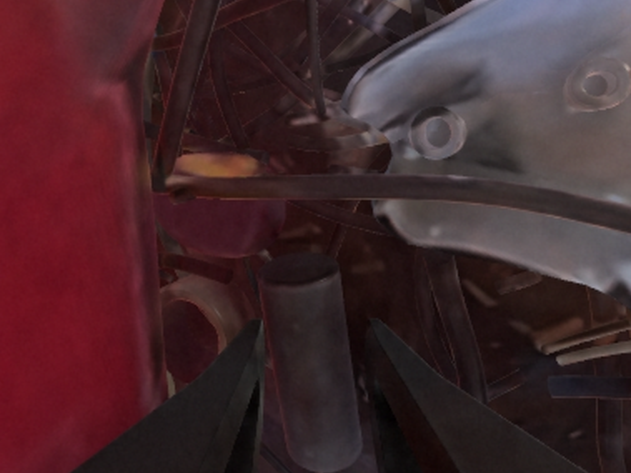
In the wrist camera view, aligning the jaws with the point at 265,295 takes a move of 1.3 cm to the left and 0.9 cm up.
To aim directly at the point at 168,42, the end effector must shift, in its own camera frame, up.
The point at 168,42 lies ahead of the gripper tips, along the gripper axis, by 2.9 cm.
